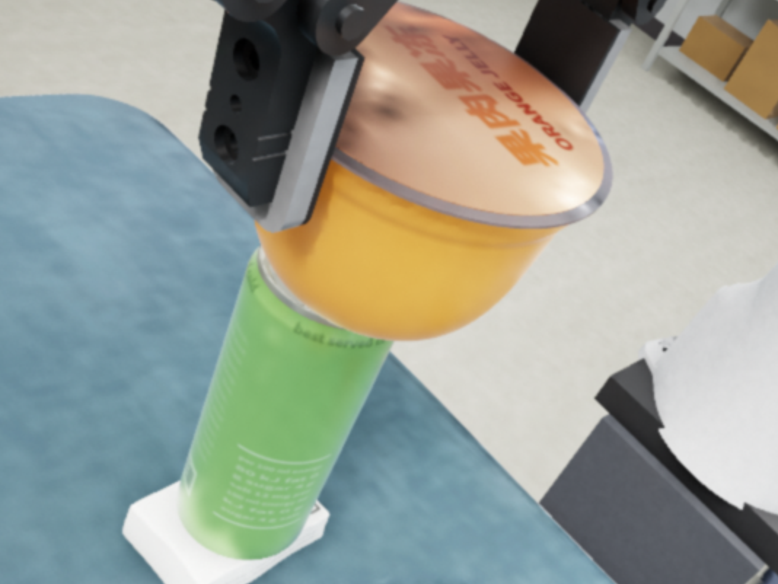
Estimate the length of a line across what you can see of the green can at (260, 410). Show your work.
Real span ≈ 5.5 cm
Edge pixels: (209, 385), (341, 449)
Span in pixels = √((341 - 209)² + (449 - 385)²) = 147 px
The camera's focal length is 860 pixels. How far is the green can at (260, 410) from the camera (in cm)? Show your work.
Depth = focal length · real span / span in pixels = 860 · 5.5 / 147 = 32.2 cm
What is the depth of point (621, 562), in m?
0.61
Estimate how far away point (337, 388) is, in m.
0.30
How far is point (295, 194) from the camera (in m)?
0.15
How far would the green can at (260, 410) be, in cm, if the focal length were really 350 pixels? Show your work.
Depth = focal length · real span / span in pixels = 350 · 5.5 / 147 = 13.1 cm
